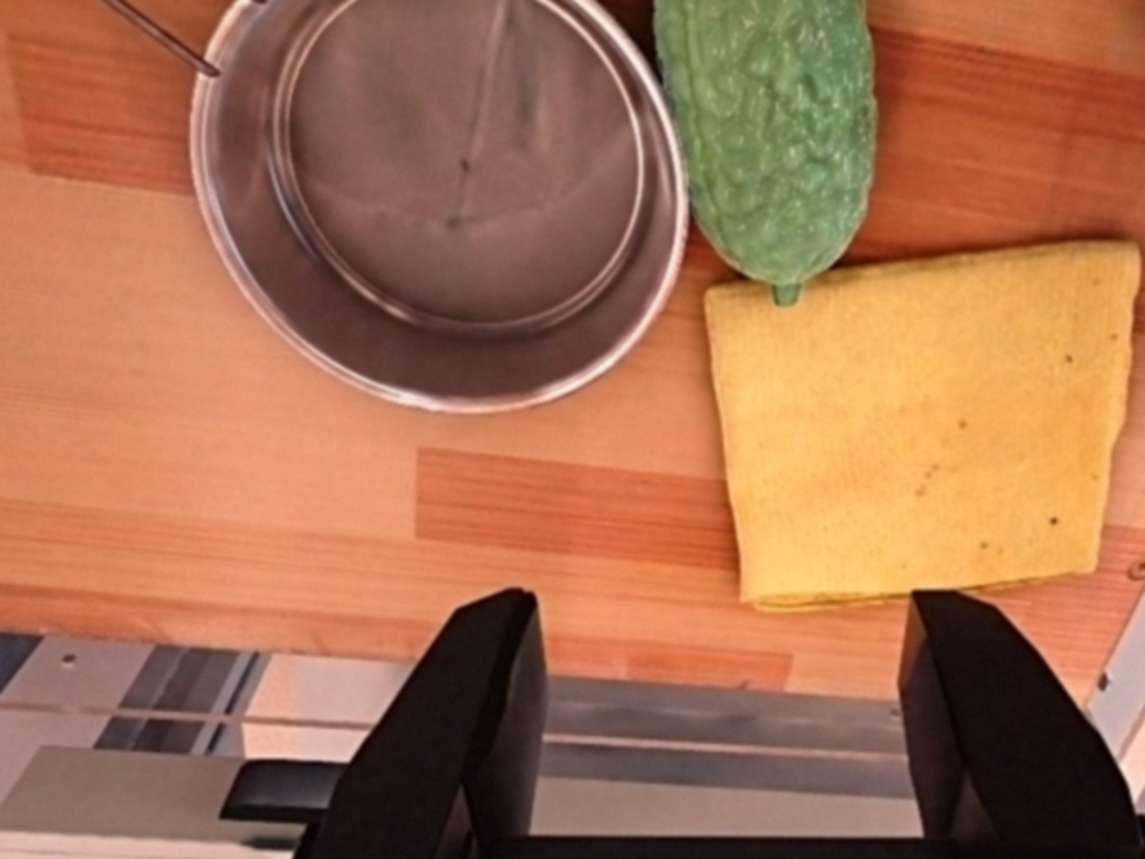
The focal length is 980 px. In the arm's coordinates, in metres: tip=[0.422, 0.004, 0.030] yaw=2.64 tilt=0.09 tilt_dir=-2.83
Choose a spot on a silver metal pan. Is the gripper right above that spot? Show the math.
Silver metal pan: at (388, 212)
Where the gripper would land: (691, 320)
Error right in the picture ≈ -0.070 m
Error up in the picture ≈ 0.029 m
Picture right, in the arm's axes = (cos(yaw), sin(yaw)) = (cos(2.64), sin(2.64)) = (-0.877, 0.481)
Picture up, in the arm's axes = (-sin(yaw), cos(yaw)) = (-0.481, -0.877)
Move = error right · picture right + error up · picture up = -0.070 · (-0.877, 0.481) + 0.029 · (-0.481, -0.877) = (0.047, -0.059) m
Goal = tip + move = (0.422, 0.004) + (0.047, -0.059) = (0.469, -0.055) m
Length of the move = √(0.047² + (-0.059)²) = 0.075 m
Lined up (within 0.02 m)? 0.075 ≥ 0.02, so no
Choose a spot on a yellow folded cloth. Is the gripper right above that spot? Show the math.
Yellow folded cloth: at (845, 459)
Where the gripper would land: (691, 320)
Error right in the picture ≈ 0.041 m
Error up in the picture ≈ -0.039 m
Picture right, in the arm's axes = (cos(yaw), sin(yaw)) = (cos(2.64), sin(2.64)) = (-0.877, 0.481)
Picture up, in the arm's axes = (-sin(yaw), cos(yaw)) = (-0.481, -0.877)
Move = error right · picture right + error up · picture up = 0.041 · (-0.877, 0.481) + (-0.039) · (-0.481, -0.877) = (-0.017, 0.054) m
Goal = tip + move = (0.422, 0.004) + (-0.017, 0.054) = (0.405, 0.058) m
Length of the move = √((-0.017)² + 0.054²) = 0.057 m
Lined up (within 0.02 m)? 0.057 ≥ 0.02, so no
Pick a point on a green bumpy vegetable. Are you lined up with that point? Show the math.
Green bumpy vegetable: at (749, 23)
Where the gripper would land: (691, 320)
Error right in the picture ≈ 0.010 m
Error up in the picture ≈ 0.074 m
Picture right, in the arm's axes = (cos(yaw), sin(yaw)) = (cos(2.64), sin(2.64)) = (-0.877, 0.481)
Picture up, in the arm's axes = (-sin(yaw), cos(yaw)) = (-0.481, -0.877)
Move = error right · picture right + error up · picture up = 0.010 · (-0.877, 0.481) + 0.074 · (-0.481, -0.877) = (-0.044, -0.060) m
Goal = tip + move = (0.422, 0.004) + (-0.044, -0.060) = (0.378, -0.056) m
Length of the move = √((-0.044)² + (-0.060)²) = 0.074 m
Lined up (within 0.02 m)? 0.074 ≥ 0.02, so no
